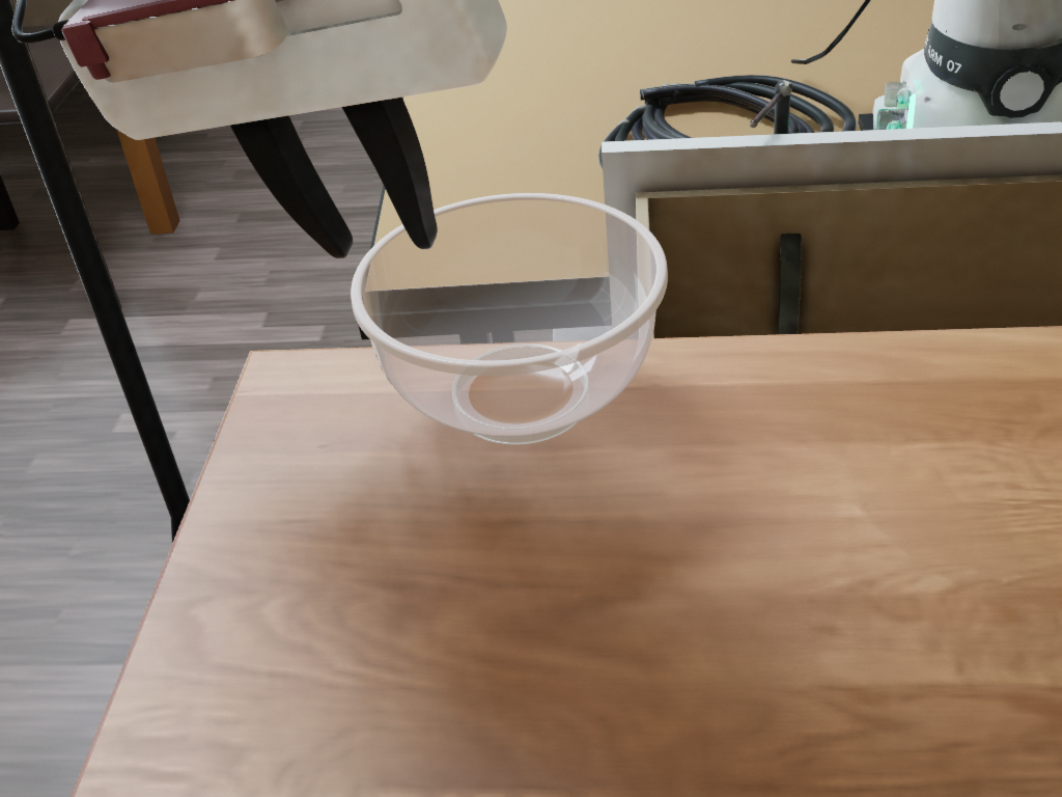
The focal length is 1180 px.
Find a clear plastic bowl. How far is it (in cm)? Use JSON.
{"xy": [530, 268], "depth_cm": 67.6}
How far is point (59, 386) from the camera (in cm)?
223.1
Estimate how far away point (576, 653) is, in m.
0.509
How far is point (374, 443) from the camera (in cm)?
62.9
